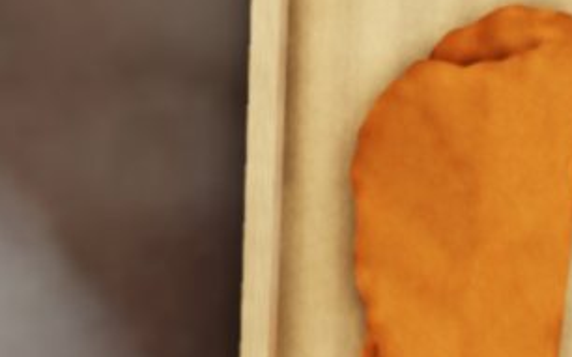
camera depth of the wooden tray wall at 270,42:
181 mm
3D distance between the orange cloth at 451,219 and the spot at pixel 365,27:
66 mm
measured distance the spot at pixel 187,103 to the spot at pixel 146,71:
17 mm
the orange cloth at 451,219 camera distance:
178 mm
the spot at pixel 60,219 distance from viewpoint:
216 mm
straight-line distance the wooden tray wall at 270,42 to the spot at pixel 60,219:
94 mm
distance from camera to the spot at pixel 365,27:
194 mm
